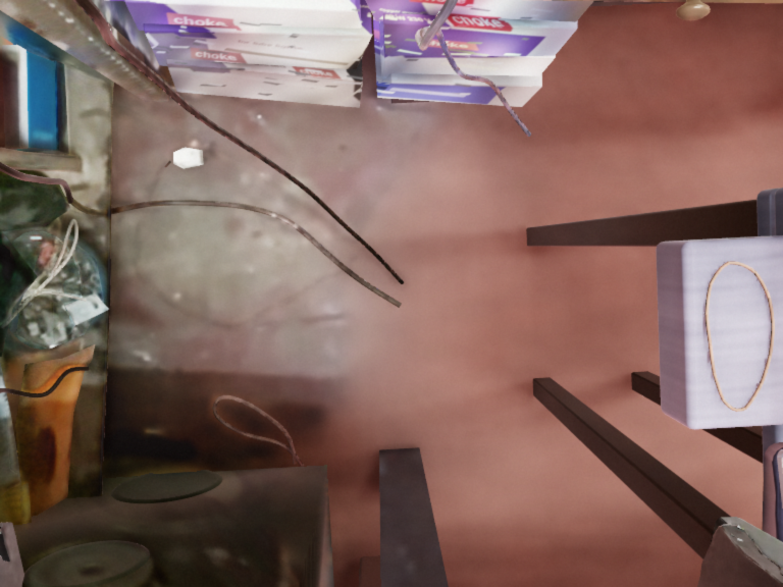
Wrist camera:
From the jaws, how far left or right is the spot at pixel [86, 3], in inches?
left: 4.7 in
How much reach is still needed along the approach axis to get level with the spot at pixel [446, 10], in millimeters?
277 mm
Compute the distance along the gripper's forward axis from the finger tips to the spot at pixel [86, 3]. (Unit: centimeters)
26.9 cm
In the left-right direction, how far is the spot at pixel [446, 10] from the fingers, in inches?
right: 1.2 in
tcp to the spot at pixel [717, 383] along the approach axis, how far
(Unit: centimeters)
23.3 cm
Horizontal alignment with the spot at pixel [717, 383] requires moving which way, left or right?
right
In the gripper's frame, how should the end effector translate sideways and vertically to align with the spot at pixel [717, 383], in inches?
right: 6.4 in; down: 5.2 in
